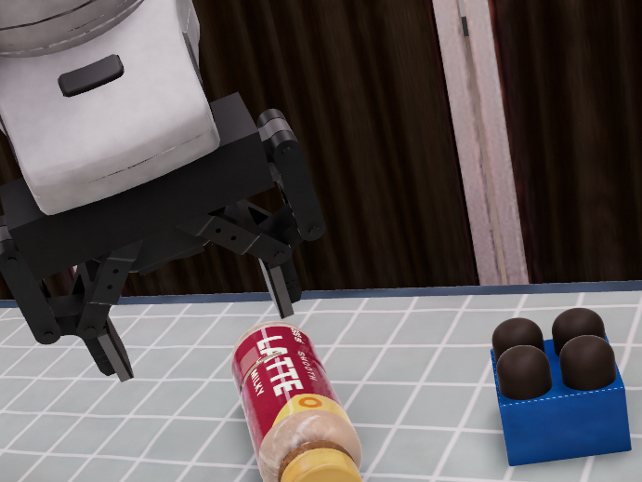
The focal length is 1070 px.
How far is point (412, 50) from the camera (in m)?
1.022
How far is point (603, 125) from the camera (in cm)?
100.6
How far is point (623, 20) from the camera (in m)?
0.955
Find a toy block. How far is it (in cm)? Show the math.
Location: (570, 395)
Endpoints: (551, 331), (571, 458)
Size in the image = √((571 − 551)² + (458 − 331)²) = 129 px
Physical size ≈ 6.9 cm
Distance = focal length × physical size / size in the image = 1070 × 6.9 / 129 = 57.2 cm
